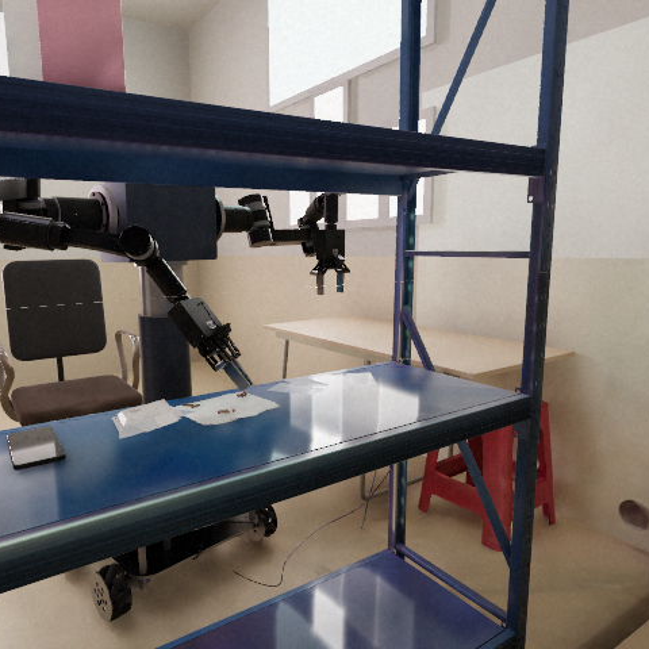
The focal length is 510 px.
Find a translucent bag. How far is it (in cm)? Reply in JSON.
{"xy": [130, 413], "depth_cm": 93.7}
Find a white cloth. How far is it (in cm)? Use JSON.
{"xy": [210, 414], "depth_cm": 97.9}
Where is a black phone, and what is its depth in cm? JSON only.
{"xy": [35, 450], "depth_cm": 80.1}
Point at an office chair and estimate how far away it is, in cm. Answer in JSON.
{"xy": [58, 279], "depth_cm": 240.0}
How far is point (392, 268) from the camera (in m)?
2.615
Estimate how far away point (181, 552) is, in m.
1.550
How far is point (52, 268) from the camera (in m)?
2.386
